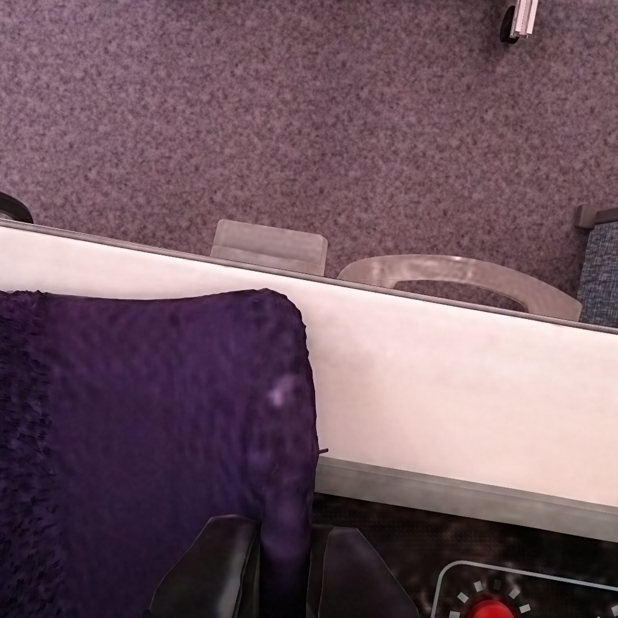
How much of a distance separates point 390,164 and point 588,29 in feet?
0.985

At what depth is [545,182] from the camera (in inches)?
31.39

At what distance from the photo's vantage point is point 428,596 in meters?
0.161

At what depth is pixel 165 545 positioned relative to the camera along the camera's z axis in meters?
0.149

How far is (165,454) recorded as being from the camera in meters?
0.148

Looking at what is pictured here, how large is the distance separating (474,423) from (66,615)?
0.112 m

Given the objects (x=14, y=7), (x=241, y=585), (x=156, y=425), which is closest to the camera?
(x=241, y=585)

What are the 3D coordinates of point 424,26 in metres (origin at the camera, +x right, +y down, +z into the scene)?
(0.145, -0.354, 0.785)

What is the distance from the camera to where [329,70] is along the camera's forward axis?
787 mm

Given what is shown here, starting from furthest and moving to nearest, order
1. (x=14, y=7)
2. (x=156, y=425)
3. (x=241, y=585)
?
1. (x=14, y=7)
2. (x=156, y=425)
3. (x=241, y=585)

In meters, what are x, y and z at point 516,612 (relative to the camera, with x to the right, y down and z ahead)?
(0.054, 0.079, 0.162)

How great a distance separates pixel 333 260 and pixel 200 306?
65.9cm

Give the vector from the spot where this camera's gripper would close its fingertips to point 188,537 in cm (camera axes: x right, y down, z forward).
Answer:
(-2.3, -0.1, 1.9)

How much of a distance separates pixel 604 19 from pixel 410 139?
0.939 ft

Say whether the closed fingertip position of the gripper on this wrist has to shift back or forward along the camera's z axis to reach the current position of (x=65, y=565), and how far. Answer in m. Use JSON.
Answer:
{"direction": "forward", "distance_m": 0.025}

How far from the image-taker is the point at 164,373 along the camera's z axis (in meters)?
0.148

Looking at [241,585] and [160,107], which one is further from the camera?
[160,107]

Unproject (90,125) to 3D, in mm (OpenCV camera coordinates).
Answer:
(-275, -231, 787)

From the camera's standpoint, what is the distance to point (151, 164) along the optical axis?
2.592ft

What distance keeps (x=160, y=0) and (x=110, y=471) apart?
771 mm

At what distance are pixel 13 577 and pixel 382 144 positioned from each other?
715 millimetres

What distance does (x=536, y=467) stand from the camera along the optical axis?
16.4 cm

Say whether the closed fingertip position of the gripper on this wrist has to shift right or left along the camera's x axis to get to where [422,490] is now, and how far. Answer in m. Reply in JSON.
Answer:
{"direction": "right", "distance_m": 0.034}

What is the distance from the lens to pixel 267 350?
137 millimetres

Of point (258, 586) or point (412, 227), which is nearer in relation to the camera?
point (258, 586)

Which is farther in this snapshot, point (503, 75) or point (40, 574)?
point (503, 75)

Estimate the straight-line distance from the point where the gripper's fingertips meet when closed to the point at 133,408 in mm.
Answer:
53
